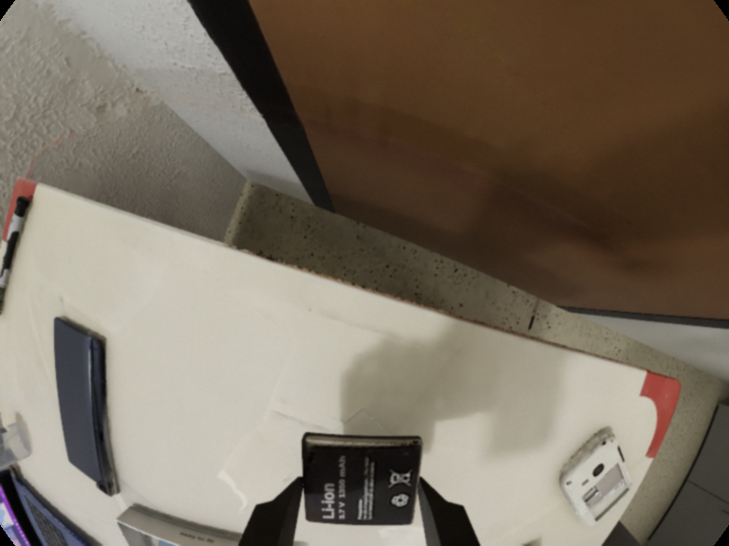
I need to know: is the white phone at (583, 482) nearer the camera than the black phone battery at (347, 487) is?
no

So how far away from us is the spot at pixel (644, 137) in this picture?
I'd estimate 14.5 centimetres.

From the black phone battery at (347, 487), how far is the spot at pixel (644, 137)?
Around 29.7 centimetres, point to point.

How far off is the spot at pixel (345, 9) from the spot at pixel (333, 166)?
Somewhere around 36.4 centimetres.

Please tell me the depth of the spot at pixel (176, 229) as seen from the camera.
17.6 centimetres.

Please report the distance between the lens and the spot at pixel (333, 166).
About 52.5 centimetres from the camera.

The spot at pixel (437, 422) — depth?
I'd say 17.0 centimetres.

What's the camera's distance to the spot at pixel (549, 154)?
Somewhere near 23.9 centimetres.

